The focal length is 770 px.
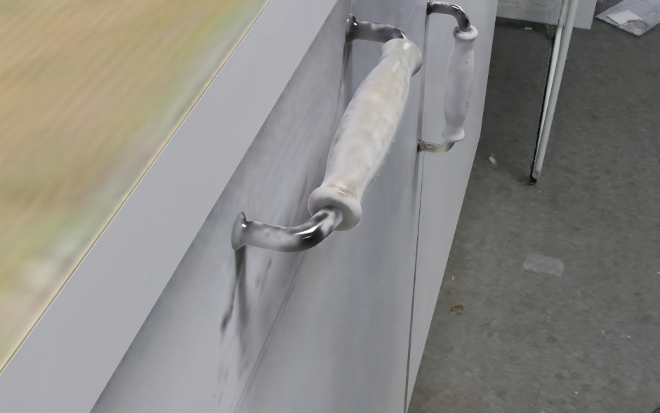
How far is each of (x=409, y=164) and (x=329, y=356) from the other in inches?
8.42

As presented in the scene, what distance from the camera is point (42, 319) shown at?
11.4 cm

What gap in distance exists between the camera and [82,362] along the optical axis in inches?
5.00

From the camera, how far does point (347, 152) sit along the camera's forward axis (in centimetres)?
26.1

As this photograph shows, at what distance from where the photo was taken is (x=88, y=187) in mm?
133

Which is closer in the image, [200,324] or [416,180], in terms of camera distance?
[200,324]

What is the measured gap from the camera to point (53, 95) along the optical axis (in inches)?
6.06

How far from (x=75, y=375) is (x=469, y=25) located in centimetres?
46.9

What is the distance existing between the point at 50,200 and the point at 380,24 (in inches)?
8.90

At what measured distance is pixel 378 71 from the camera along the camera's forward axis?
0.295 metres

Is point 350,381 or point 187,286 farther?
point 350,381

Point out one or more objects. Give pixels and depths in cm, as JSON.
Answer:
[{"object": "plastic bag", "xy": [619, 15], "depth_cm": 191.2}]

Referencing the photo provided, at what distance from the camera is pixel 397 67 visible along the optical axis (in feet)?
0.982

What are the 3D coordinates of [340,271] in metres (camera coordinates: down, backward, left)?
(0.036, -0.425, -0.006)

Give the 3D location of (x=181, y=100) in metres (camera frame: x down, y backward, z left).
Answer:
(-0.021, -0.151, 0.029)

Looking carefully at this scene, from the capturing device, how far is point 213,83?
0.158 metres

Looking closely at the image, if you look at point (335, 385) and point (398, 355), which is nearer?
point (335, 385)

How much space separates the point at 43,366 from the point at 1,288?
0.045 feet
